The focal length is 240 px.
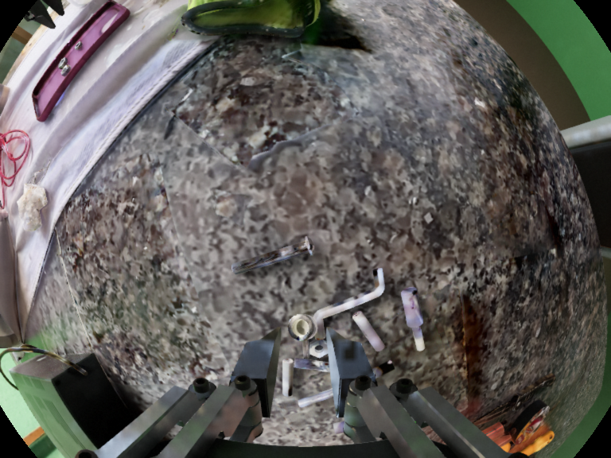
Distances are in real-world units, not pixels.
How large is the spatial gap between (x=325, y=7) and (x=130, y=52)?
16.6 cm

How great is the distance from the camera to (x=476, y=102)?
0.143 meters

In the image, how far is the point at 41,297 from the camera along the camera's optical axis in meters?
0.146

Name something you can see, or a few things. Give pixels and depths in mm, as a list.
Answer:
- crumpled scrap [32,218]: 126 mm
- loose socket [300,327]: 140 mm

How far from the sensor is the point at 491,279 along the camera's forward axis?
0.478 ft

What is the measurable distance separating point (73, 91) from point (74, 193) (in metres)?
0.119

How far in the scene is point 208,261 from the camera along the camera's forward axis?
0.145 meters

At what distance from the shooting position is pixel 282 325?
14.6 cm

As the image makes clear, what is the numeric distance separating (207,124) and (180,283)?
108 millimetres

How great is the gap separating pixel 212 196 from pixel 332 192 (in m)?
0.075

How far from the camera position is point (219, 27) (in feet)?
0.430

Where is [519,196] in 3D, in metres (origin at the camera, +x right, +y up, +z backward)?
(0.177, 0.027, -0.144)

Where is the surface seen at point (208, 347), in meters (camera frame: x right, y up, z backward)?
(-0.068, -0.083, -0.146)

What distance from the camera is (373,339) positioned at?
5.45 inches

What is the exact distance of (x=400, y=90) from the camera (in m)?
0.143
